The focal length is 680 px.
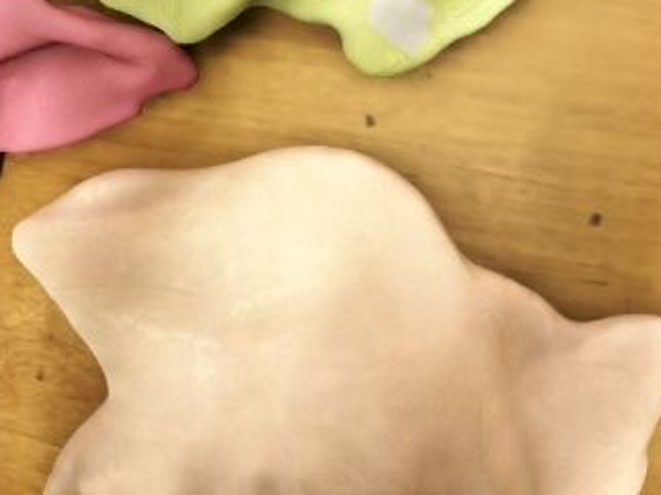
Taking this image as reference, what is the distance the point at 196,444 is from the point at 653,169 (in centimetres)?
19.3

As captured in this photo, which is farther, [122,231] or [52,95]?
[52,95]

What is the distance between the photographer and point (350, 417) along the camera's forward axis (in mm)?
210

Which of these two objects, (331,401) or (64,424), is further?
(64,424)

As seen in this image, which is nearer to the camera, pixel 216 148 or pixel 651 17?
pixel 651 17

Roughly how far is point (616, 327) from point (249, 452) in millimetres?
133

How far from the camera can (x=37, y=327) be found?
29.3 cm

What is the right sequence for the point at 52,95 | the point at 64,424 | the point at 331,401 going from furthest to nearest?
1. the point at 64,424
2. the point at 52,95
3. the point at 331,401

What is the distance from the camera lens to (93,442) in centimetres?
23.8

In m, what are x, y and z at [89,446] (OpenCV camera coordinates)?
(-0.092, 0.072, 0.237)

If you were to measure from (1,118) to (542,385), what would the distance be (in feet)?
0.799

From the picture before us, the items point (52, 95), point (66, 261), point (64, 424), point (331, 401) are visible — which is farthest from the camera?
point (64, 424)

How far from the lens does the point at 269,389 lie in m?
0.222

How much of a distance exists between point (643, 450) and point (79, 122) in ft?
0.834

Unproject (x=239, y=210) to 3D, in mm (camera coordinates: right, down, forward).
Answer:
(-30, -12, 224)

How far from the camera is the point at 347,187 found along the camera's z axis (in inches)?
9.01

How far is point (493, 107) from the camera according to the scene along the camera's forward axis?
24.5 centimetres

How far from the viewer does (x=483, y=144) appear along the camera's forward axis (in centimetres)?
24.7

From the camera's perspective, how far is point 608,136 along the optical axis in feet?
0.779

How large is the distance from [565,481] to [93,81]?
9.28 inches

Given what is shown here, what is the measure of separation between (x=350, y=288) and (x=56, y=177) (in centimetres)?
14.7

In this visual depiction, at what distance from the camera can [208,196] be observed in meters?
0.230

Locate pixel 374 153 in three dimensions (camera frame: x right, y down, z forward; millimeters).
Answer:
(16, -35, 255)
